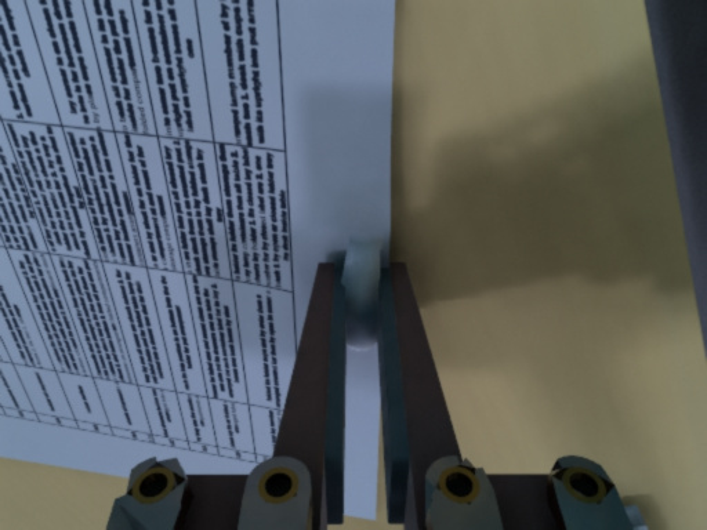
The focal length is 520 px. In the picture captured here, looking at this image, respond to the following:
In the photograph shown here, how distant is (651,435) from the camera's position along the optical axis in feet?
0.534

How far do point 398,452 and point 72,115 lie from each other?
11.6cm

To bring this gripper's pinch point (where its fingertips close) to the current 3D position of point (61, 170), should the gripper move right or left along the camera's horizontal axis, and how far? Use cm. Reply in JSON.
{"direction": "left", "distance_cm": 8.3}

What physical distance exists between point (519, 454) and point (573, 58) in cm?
12.9

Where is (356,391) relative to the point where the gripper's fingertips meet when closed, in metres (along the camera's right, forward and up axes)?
(-0.001, 0.029, -0.032)

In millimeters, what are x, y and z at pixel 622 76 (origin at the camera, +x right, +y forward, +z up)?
(56, 109, 40)

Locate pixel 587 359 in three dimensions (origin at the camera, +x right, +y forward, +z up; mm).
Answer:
(68, 151, -28)

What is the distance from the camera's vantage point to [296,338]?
160 mm

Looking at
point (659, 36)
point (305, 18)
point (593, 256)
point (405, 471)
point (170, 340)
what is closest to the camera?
point (405, 471)

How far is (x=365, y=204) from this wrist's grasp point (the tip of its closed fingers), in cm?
2.7

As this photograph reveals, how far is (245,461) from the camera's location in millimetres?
202

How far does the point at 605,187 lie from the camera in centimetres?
12.2

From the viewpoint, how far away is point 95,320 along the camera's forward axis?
0.174 m

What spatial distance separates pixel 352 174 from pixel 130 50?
59 millimetres

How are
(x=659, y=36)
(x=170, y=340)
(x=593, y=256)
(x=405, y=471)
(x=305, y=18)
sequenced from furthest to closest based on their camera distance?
1. (x=659, y=36)
2. (x=170, y=340)
3. (x=593, y=256)
4. (x=305, y=18)
5. (x=405, y=471)

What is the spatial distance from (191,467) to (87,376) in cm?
5.6

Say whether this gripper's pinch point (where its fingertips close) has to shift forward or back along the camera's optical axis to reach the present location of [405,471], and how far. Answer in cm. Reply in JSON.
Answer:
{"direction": "back", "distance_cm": 5.1}

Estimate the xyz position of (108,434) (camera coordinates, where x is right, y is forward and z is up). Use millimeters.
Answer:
(-99, 209, -68)

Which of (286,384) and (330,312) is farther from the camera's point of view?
(286,384)

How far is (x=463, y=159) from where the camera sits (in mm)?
125

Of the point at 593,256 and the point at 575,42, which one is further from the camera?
the point at 593,256

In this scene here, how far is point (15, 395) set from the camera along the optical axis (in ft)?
0.674

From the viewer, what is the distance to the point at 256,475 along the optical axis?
0.254 ft

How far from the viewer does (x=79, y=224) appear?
0.153 metres

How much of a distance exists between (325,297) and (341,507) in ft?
0.153

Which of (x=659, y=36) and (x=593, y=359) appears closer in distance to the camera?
(x=593, y=359)

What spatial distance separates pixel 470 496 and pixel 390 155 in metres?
0.077
